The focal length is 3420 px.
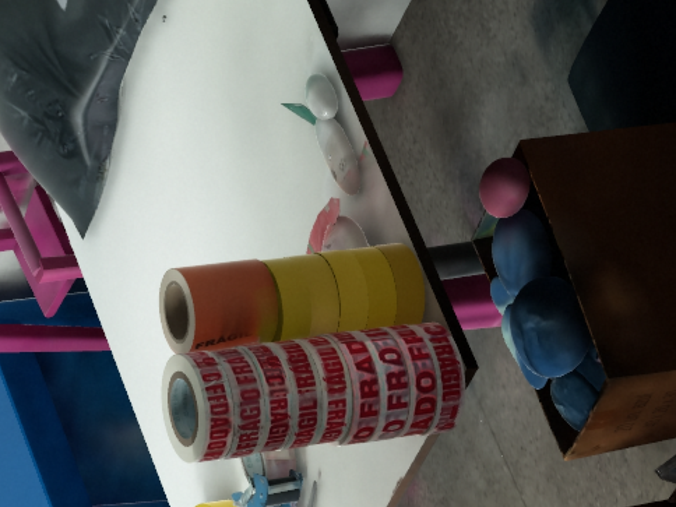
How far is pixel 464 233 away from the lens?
19.637 feet

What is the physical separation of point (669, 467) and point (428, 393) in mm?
534

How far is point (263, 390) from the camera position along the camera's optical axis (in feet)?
14.270

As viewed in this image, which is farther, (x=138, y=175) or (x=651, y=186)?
(x=138, y=175)

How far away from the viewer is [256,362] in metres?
4.367

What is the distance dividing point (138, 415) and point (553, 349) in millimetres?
894

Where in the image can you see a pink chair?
(53, 280)

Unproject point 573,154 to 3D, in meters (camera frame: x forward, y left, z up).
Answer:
(5.012, -0.345, 0.145)

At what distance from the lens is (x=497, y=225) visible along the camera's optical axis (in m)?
5.090

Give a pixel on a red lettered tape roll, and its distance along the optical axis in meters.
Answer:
(249, 384), 4.345 meters

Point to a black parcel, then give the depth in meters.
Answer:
(71, 52), 5.324 meters

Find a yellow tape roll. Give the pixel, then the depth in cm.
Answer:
[298, 321], 446.9 cm

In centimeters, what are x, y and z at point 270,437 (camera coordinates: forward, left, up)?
(437.2, 8.6, -23.5)

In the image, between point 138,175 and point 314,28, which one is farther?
point 138,175

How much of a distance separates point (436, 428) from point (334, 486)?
0.409m

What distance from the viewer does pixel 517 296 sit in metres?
4.907

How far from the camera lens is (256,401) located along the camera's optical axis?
434.4cm

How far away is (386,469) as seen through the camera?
4708 mm

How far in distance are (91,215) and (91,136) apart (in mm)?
181

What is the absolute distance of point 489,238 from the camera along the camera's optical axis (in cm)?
517.1

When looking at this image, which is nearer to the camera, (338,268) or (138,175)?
(338,268)
